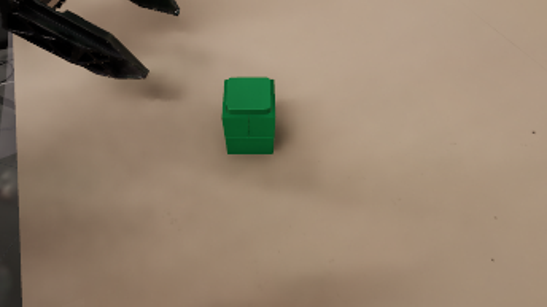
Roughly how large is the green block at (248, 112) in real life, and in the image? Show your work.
Physical size ≈ 5.1 cm
Endpoints: (248, 76), (248, 154)
Apparent size = 154 − 76 = 78 px
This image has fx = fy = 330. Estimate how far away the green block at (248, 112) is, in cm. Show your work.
Distance = focal length × physical size ÷ apparent size = 330 × 5.1 ÷ 78 = 21.6 cm
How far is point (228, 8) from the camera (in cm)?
31.2
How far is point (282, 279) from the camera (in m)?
0.182
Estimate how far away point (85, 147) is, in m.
0.229
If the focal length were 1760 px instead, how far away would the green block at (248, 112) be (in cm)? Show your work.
Distance = focal length × physical size ÷ apparent size = 1760 × 5.1 ÷ 78 = 115.1 cm
